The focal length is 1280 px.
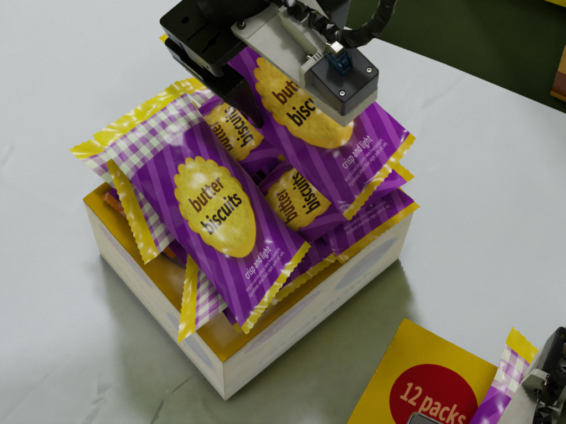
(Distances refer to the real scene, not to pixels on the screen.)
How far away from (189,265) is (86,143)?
0.440 feet

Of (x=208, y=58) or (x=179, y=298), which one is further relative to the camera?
(x=179, y=298)

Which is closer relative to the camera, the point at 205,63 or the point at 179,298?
the point at 205,63

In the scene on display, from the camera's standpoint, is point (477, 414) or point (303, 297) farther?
point (303, 297)

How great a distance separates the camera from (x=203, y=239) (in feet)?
2.94

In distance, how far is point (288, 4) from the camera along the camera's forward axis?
2.463 ft

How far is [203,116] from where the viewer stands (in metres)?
0.95

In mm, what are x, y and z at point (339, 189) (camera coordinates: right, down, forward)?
(37, -15, 849)

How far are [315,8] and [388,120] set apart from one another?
0.12m

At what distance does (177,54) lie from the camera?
2.691 ft

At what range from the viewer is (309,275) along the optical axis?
0.94 metres

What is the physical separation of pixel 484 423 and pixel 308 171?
21.0 centimetres

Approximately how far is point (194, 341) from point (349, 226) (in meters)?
0.15

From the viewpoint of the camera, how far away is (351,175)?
2.790 feet

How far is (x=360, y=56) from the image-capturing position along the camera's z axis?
74.7 cm

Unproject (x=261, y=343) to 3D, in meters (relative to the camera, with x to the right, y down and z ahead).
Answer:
(-0.017, 0.101, 0.983)

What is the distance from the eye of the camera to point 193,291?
91.3 cm
